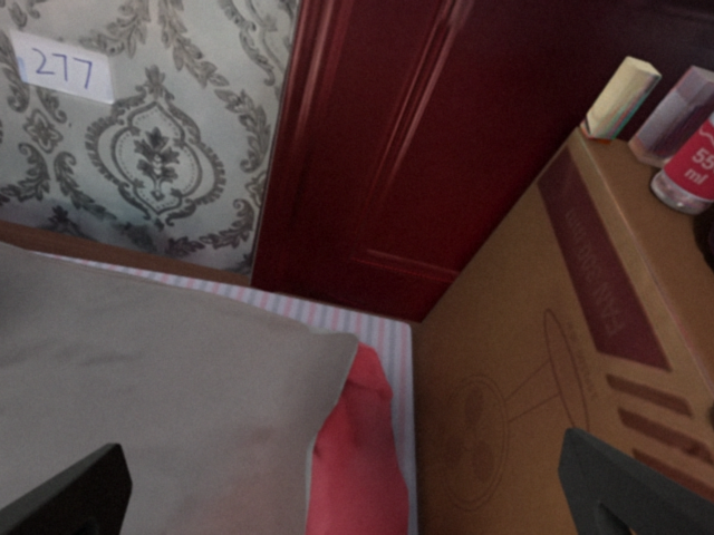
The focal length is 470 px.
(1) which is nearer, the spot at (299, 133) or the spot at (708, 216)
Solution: spot at (708, 216)
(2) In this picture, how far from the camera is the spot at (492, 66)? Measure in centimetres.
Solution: 59.8
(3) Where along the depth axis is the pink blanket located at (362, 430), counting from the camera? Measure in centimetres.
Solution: 76.9
